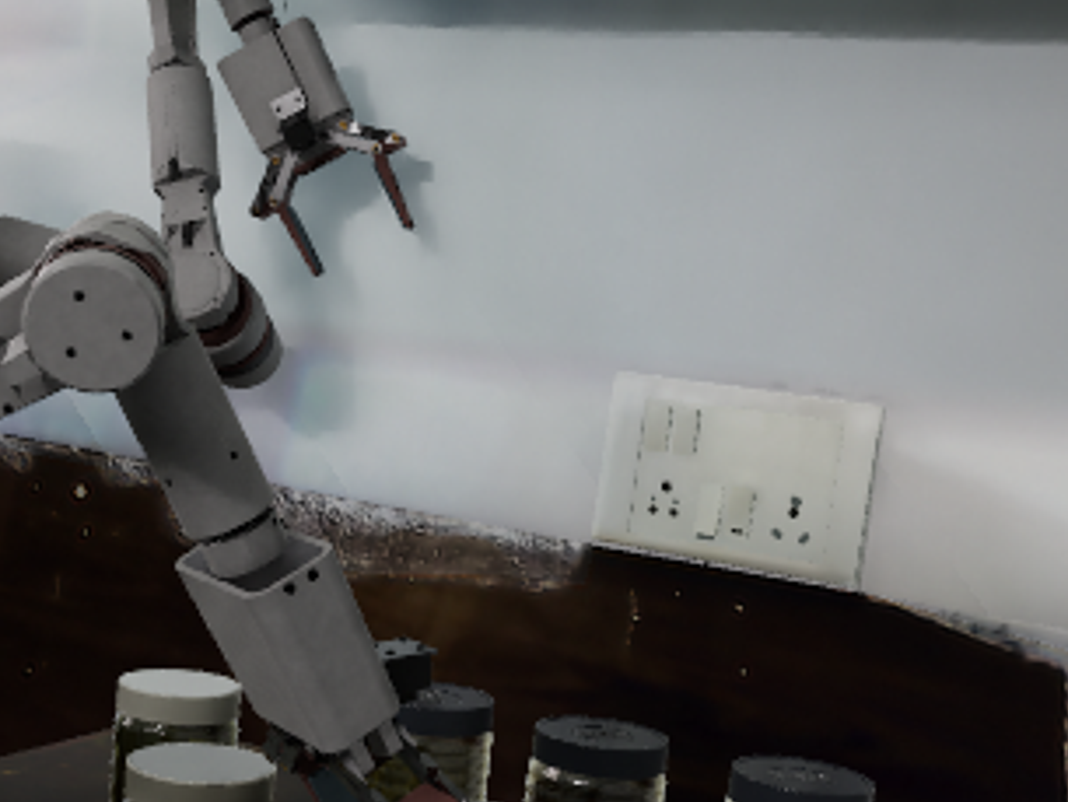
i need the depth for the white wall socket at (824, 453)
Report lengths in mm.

1193 mm

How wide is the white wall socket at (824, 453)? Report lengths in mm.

141 mm

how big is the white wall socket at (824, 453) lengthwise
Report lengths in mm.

225 mm

